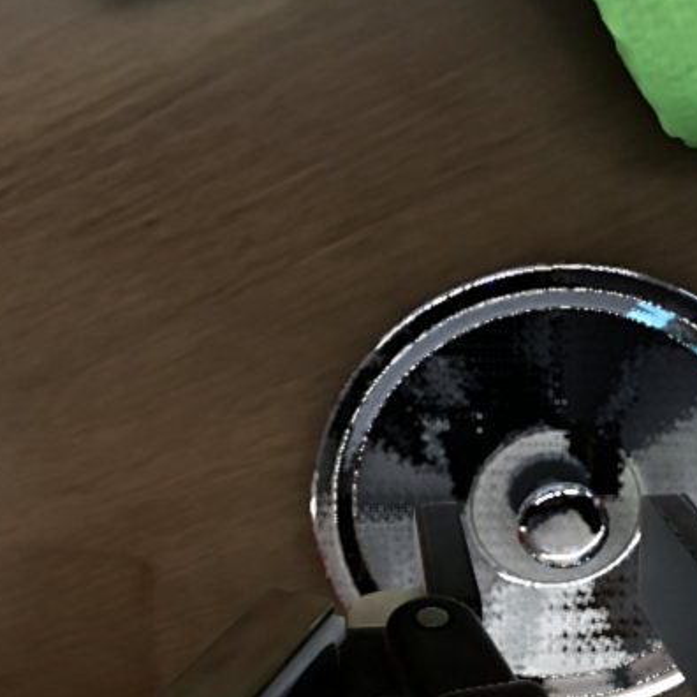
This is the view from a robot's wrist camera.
From the surface at column 414, row 187 to the surface at column 488, row 270 it is 2.1 cm.
The estimated depth of the surface at column 115, row 51 from the camera is 17.3 cm.
From the lens, the surface at column 488, row 270 is about 18.0 cm away.
distance from the surface at column 115, row 51 to the surface at column 73, row 254 is roughly 3.9 cm
The vector from the surface at column 532, row 210 to the surface at column 83, row 176 has a length of 8.5 cm.
